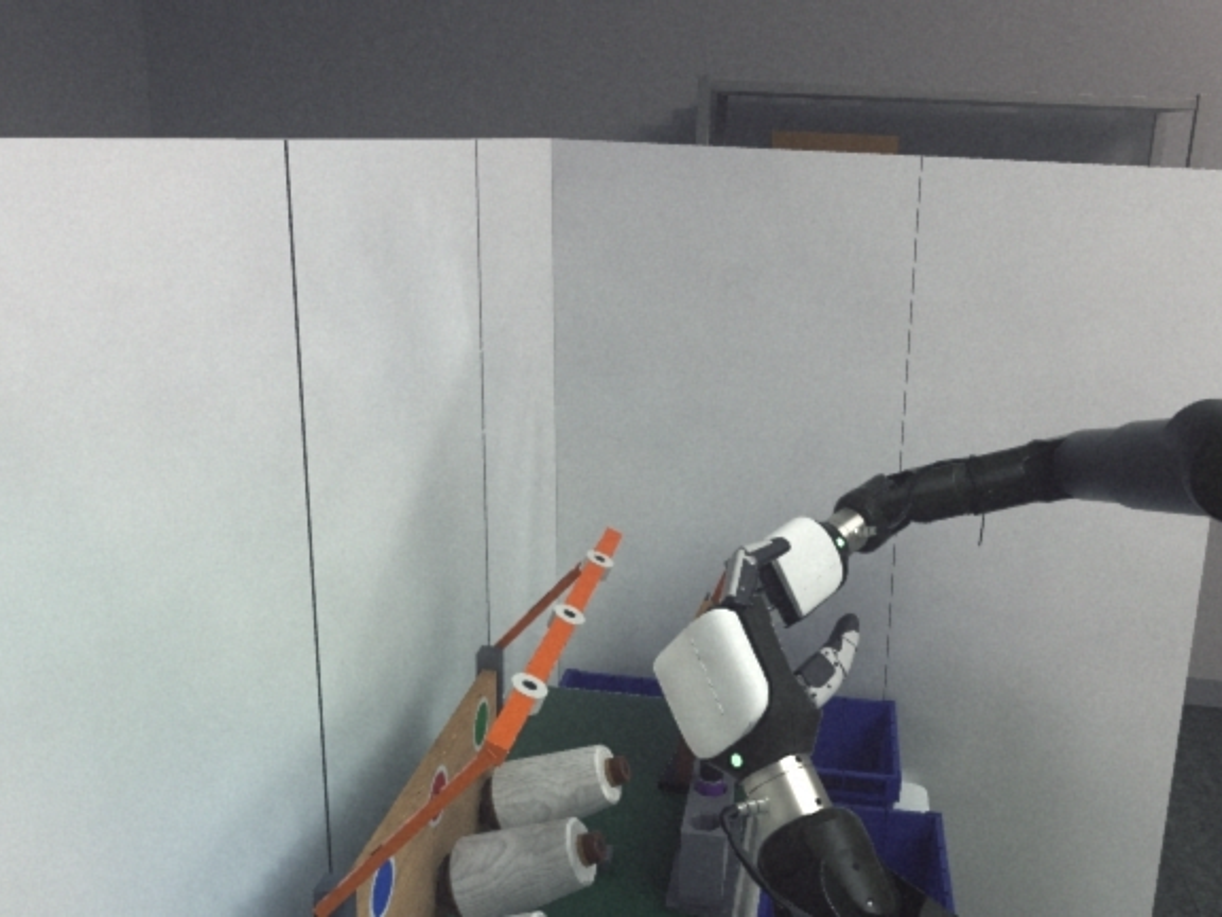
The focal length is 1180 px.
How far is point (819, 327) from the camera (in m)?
1.59
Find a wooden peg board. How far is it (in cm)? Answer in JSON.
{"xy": [457, 811], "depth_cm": 104.0}
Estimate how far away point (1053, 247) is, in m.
1.49
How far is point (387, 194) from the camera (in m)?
1.05
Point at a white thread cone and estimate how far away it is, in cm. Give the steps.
Pixel: (474, 864)
Opposite edges: (445, 883), (606, 855)
Size in the image = √((606 - 445)² + (883 - 855)²) = 163 px
Physical size ≈ 13.3 cm
Depth = focal length × physical size / size in the image = 1180 × 13.3 / 163 = 96.3 cm
